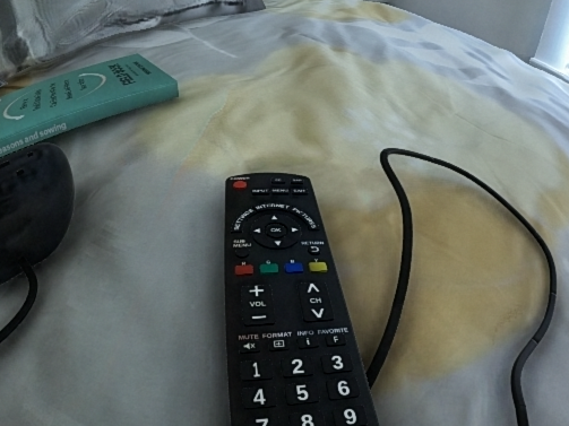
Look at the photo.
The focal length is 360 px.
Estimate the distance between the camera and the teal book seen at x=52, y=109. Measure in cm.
26.7 cm
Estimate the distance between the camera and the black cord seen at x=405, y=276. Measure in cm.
16.2 cm
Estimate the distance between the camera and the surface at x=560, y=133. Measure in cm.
34.7 cm
